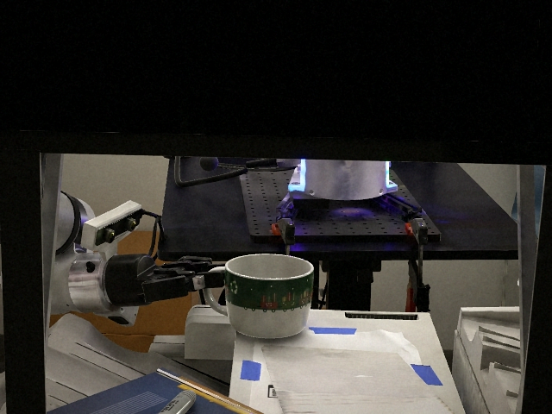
**Depth to the white paper sheet at (260,402), please. I need it in m. A rough figure will do.**
1.3 m

**Depth to the white green mug at (268,285), please. I need it in m. A rough figure will do.**
1.4 m

**Depth to the marker at (178,407), please. I need it in m. A rough figure will do.**
1.1 m

**Depth to the spot at (334,329), please. I need it in m. A rough figure will do.**
1.5 m

